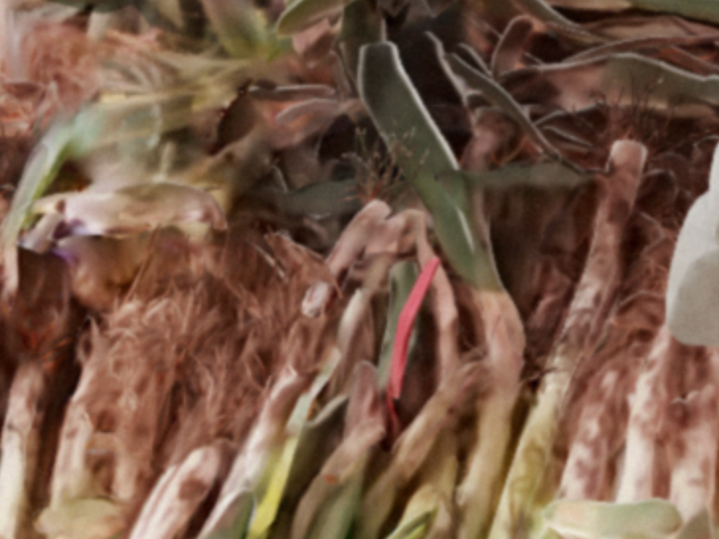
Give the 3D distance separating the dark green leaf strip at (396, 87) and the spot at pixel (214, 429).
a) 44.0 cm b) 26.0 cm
b)
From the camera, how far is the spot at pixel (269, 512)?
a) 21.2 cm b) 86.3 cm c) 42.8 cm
b)
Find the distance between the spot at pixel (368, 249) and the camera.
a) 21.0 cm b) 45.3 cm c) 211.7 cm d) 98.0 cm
d)
